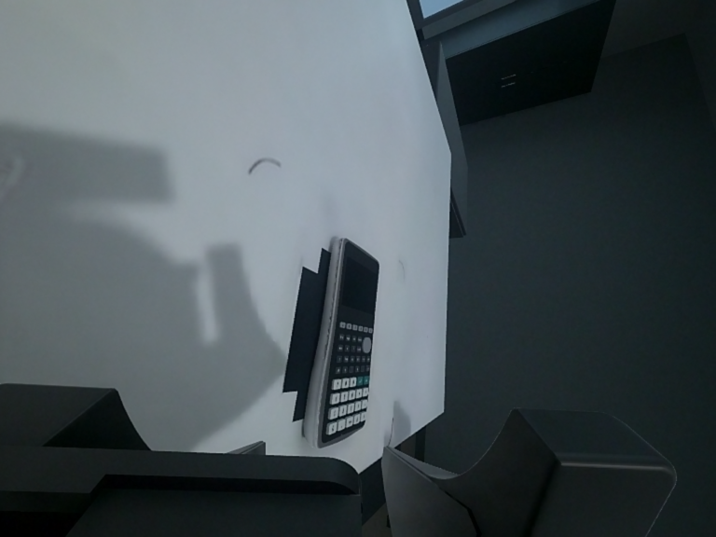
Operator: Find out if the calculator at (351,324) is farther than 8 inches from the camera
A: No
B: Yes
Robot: B
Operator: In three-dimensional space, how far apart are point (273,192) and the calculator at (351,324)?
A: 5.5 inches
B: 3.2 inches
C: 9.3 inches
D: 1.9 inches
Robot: A
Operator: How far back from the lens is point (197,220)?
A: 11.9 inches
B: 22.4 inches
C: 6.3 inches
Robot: C
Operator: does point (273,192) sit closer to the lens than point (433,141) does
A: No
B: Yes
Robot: B
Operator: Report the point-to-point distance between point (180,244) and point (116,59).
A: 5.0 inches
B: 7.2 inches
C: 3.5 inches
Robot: C
